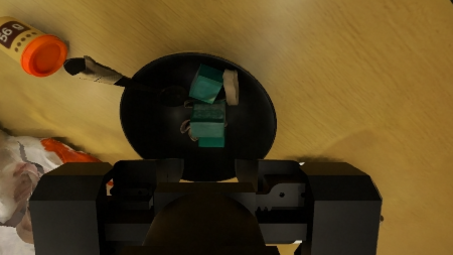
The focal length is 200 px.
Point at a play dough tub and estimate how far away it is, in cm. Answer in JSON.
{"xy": [11, 34], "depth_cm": 20.4}
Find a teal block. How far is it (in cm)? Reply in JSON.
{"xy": [200, 86], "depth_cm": 22.5}
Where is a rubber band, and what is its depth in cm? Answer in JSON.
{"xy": [233, 90], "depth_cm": 23.4}
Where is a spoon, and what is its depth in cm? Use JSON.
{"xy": [166, 96], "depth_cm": 24.5}
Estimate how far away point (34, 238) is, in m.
0.100
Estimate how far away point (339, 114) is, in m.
0.269
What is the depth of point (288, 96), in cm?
26.0
